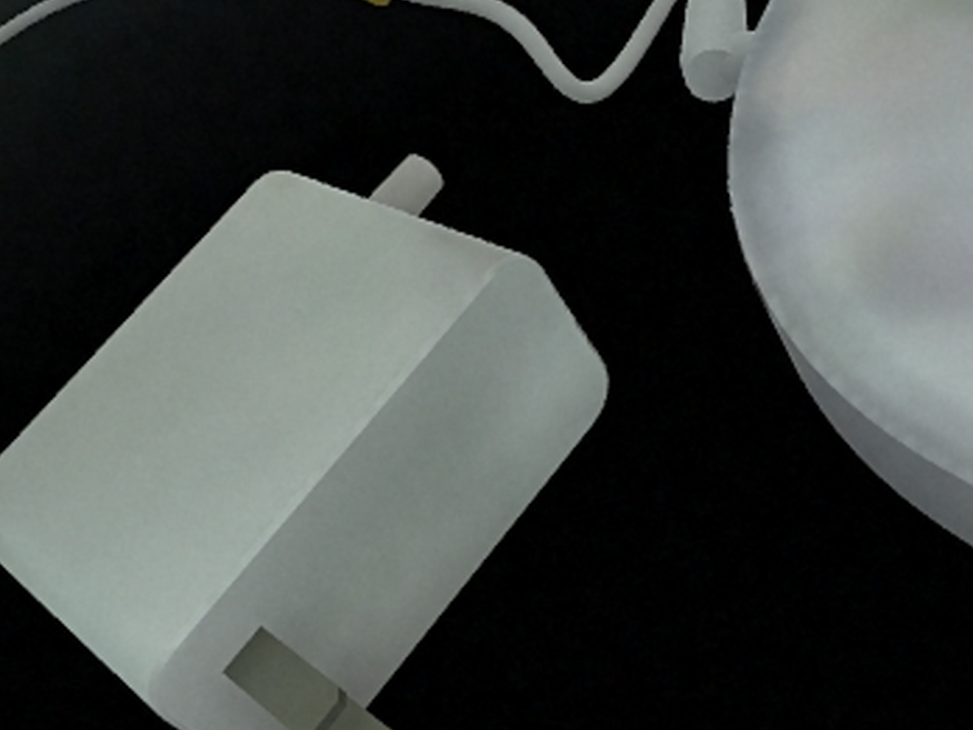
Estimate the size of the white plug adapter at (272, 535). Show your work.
True size ≈ 6.4 cm
Edge pixels: (131, 687), (530, 258)
Size in the image = √((530 - 131)² + (687 - 258)²) = 586 px
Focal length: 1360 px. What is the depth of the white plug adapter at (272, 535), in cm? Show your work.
Depth = focal length · true size / size in the image = 1360 · 6.4 / 586 = 14.9 cm
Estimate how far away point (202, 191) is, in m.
0.252
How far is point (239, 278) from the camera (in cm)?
17.4
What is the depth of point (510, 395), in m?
0.161
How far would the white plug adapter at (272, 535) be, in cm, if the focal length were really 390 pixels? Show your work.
Depth = focal length · true size / size in the image = 390 · 6.4 / 586 = 4.3 cm
